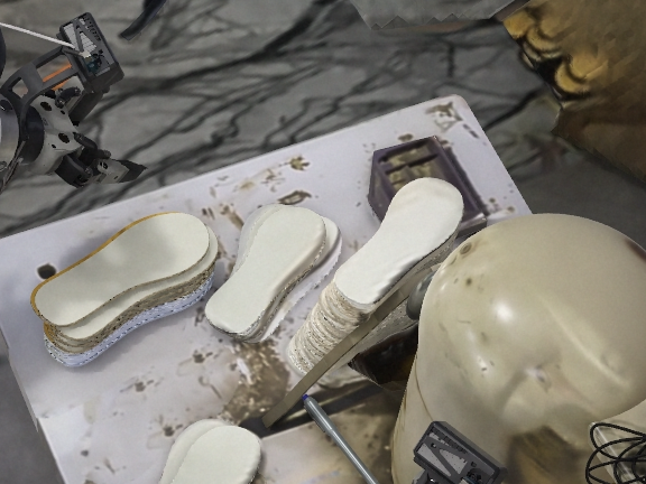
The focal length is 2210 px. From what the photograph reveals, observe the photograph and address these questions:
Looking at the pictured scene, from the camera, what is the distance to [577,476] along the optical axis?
1910mm

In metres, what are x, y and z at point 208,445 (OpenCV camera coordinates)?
(-0.112, 0.199, 2.160)

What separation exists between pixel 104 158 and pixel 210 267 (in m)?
0.213

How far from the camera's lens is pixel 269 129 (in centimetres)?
336.8

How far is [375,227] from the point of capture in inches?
91.78

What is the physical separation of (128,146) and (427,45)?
492 millimetres

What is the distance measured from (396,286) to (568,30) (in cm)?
133.4

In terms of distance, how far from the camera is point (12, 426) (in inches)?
121.69

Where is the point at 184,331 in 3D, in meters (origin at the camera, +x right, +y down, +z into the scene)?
(-0.141, 0.091, 2.247)

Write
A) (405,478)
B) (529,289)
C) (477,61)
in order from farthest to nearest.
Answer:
(477,61), (405,478), (529,289)

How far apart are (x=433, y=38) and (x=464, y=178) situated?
110.1 cm

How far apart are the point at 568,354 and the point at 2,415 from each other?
4.682 feet

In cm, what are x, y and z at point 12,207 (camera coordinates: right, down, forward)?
(-46.3, -5.1, 329.9)

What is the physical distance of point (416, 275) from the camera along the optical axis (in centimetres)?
208.6

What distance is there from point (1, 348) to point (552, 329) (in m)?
1.470

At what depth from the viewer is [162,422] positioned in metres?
2.184

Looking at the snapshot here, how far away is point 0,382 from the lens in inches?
123.25

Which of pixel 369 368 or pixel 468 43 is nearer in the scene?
pixel 369 368

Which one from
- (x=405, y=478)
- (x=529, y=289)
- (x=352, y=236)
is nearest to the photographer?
(x=529, y=289)

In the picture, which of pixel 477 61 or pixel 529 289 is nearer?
pixel 529 289

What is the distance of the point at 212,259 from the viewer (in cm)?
223.4

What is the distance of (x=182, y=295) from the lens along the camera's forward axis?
223.2 cm

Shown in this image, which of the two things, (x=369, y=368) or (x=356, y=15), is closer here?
(x=369, y=368)
